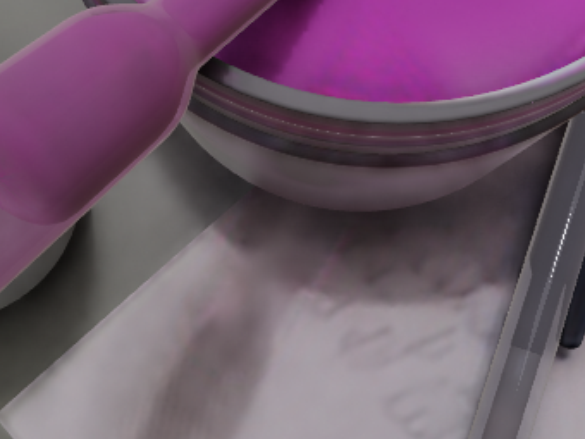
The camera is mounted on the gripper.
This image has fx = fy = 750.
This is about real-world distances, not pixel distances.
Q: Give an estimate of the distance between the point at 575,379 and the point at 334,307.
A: 4.8 cm.
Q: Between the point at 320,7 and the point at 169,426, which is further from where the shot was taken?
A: The point at 169,426.
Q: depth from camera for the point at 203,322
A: 14.5 cm.
